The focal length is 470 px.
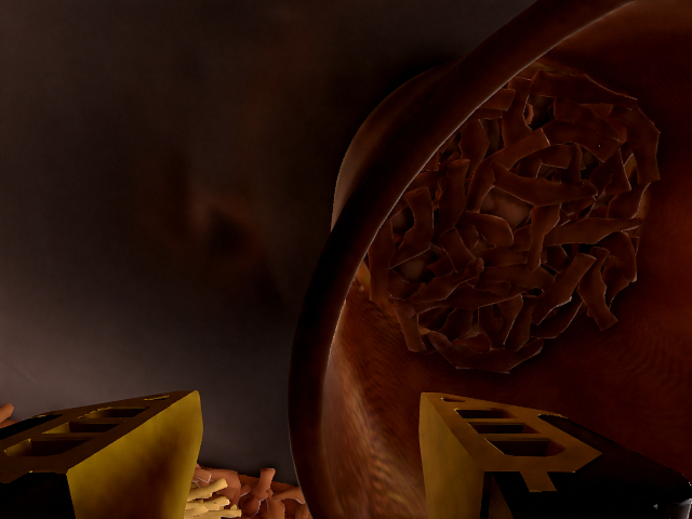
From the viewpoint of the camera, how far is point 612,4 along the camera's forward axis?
98mm

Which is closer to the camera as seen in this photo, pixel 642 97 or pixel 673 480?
pixel 673 480

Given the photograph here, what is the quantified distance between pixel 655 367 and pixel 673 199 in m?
0.102

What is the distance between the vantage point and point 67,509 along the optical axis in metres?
0.066

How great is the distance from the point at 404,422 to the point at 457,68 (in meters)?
0.201

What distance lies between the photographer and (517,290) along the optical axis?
11.59 inches

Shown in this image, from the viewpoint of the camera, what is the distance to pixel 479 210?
0.287 meters

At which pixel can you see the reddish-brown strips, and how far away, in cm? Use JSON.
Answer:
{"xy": [553, 289], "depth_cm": 29.6}

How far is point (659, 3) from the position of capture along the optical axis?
0.506 feet

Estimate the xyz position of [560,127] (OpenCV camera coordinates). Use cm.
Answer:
(11.8, -7.3, 25.9)

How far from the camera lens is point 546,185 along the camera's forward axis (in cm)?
26.7

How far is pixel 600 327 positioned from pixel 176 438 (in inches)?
11.05

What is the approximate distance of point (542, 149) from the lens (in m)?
0.264

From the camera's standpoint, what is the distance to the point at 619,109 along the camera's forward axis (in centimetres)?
25.4

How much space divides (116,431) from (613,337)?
316 mm

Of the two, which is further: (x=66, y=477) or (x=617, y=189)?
(x=617, y=189)

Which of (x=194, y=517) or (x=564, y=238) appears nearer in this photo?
(x=564, y=238)

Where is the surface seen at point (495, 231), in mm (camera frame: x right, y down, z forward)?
(88, -16, 277)
